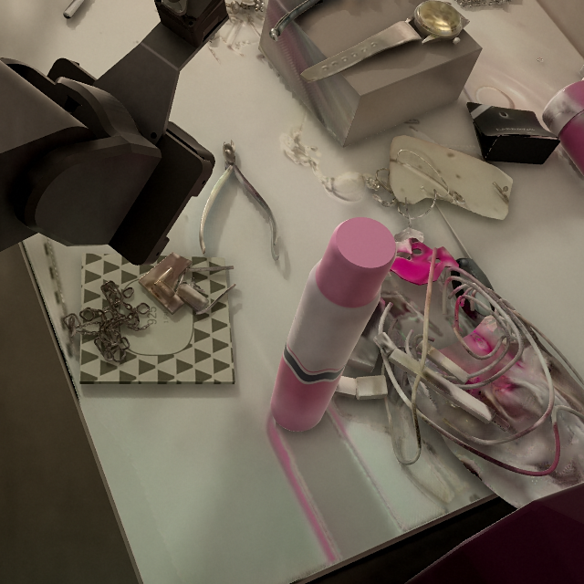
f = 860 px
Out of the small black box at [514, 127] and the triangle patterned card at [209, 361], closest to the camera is the triangle patterned card.
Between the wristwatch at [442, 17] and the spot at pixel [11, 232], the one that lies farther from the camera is the wristwatch at [442, 17].
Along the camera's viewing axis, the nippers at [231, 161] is 24.6in out.
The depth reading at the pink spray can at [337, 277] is 15.6in.
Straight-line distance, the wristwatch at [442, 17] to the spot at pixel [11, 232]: 16.6in.
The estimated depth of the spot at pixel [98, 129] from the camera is 15.3in.
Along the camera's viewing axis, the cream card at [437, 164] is 25.7in out.
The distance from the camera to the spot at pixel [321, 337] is 17.1in.
